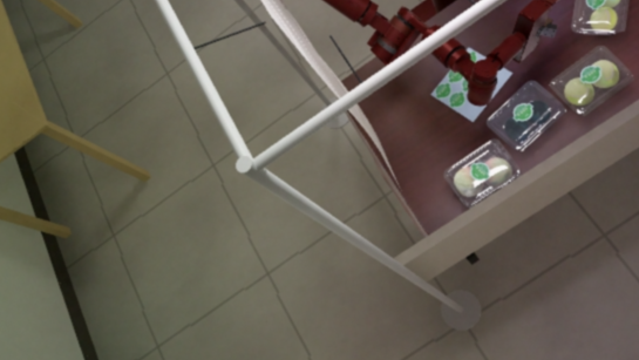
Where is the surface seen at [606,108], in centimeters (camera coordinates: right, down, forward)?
(77.3, -19.2, 172.2)

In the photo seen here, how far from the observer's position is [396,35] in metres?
1.648

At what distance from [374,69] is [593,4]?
0.645 meters

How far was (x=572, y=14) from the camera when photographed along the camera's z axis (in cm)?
183.1

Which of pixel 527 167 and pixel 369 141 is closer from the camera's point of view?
pixel 527 167

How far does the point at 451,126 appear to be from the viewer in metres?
1.864

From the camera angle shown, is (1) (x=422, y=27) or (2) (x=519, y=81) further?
(2) (x=519, y=81)

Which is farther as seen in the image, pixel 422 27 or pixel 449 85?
pixel 449 85

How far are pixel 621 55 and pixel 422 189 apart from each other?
2.133 feet

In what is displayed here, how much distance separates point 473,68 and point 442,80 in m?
0.426

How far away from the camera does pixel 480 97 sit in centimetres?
152.5

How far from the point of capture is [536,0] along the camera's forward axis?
151.6cm

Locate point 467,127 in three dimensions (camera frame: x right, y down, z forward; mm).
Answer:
(426, -152, 1846)

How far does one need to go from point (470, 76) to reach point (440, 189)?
1.339 feet

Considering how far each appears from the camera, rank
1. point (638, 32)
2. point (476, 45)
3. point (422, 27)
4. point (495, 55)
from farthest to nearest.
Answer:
point (476, 45) > point (638, 32) > point (422, 27) > point (495, 55)

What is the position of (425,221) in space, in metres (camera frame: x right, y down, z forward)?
(0.299, 0.116, 1.811)

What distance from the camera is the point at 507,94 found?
1832 millimetres

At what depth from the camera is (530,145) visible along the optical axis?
1766mm

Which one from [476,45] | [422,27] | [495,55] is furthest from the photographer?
[476,45]

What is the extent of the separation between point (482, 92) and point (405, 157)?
1.408ft

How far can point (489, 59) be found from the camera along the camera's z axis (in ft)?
4.923

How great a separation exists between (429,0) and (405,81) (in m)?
0.789

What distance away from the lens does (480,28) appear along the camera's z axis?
192.0 centimetres
